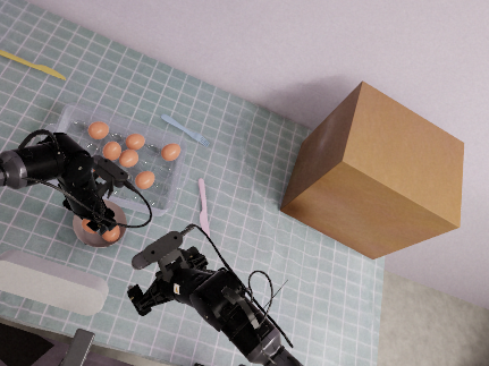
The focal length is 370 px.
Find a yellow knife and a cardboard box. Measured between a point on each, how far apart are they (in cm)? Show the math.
Yellow knife: pixel (50, 71), depth ~ 99.4 cm
Cardboard box: pixel (413, 172), depth ~ 88.2 cm
Difference in the image plane ~ 95.1 cm
Depth difference = 99.4 - 88.2 = 11.2 cm
Total distance = sqrt(difference in the image plane**2 + depth difference**2) = sqrt(95.1**2 + 11.2**2) = 95.8 cm
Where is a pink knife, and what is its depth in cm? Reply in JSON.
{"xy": [204, 219], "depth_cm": 98.4}
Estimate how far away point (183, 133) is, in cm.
106.7
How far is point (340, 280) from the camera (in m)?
1.064
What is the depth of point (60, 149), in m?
0.581
